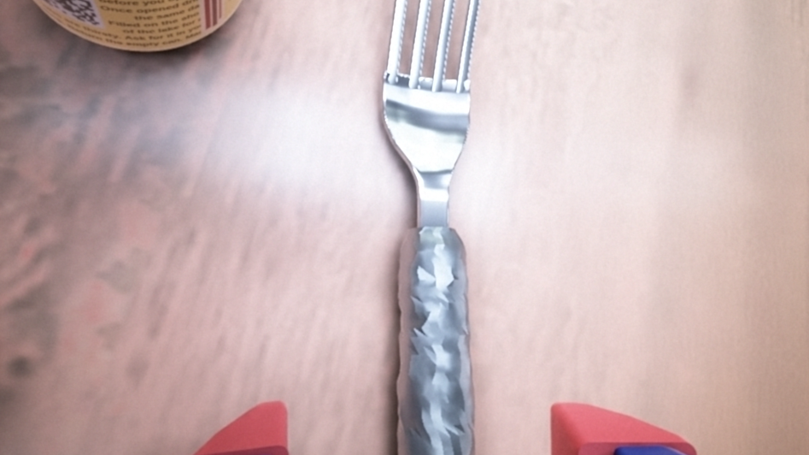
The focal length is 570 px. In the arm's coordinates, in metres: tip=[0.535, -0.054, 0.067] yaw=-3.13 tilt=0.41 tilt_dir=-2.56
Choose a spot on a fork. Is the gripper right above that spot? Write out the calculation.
Fork: at (437, 428)
Where the gripper would land: (377, 391)
Offset right in the image ≈ 0.011 m
Offset up in the image ≈ -0.006 m
Image right, in the arm's axes = (cos(yaw), sin(yaw)) = (cos(-3.13), sin(-3.13)) = (-1.000, -0.012)
Image up, in the arm's axes = (-sin(yaw), cos(yaw)) = (0.012, -1.000)
Move = offset right × image right + offset up × image up = 0.011 × (-1.000, -0.012) + (-0.006) × (0.012, -1.000) = (-0.011, 0.006) m
Goal = tip + move = (0.535, -0.054) + (-0.011, 0.006) = (0.524, -0.048) m
Distance to move = √((-0.011)² + 0.006²) = 0.013 m
Lined up (within 0.02 m)? 0.013 < 0.02, so yes
